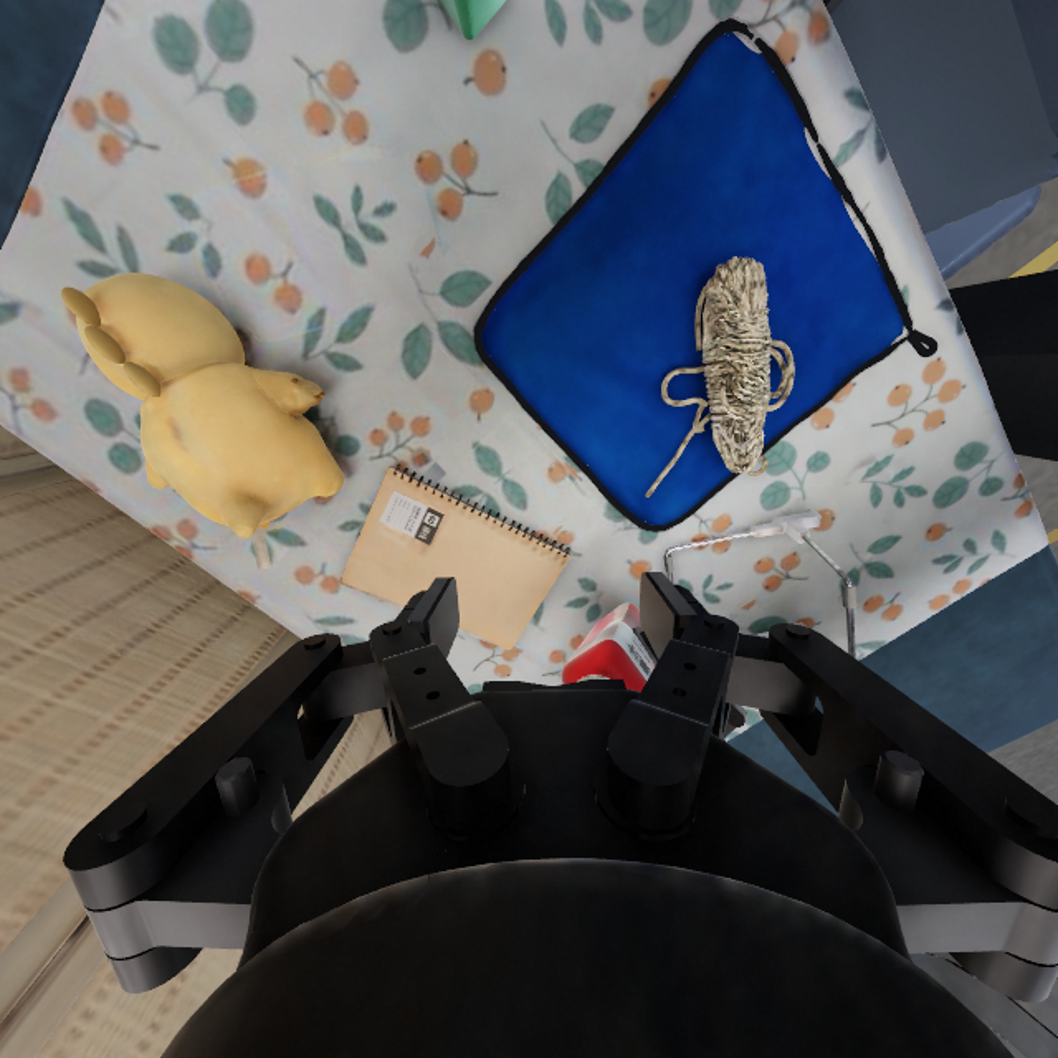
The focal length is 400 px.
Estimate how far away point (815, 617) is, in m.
0.470
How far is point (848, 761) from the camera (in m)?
0.076
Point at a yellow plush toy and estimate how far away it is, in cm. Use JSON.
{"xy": [215, 425], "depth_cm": 28.5}
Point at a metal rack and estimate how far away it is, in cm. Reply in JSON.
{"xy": [809, 519], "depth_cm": 40.6}
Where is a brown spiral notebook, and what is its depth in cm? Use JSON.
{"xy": [493, 556], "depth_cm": 42.7}
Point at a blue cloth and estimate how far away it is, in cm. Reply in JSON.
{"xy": [619, 243], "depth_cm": 32.6}
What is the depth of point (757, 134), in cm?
30.1
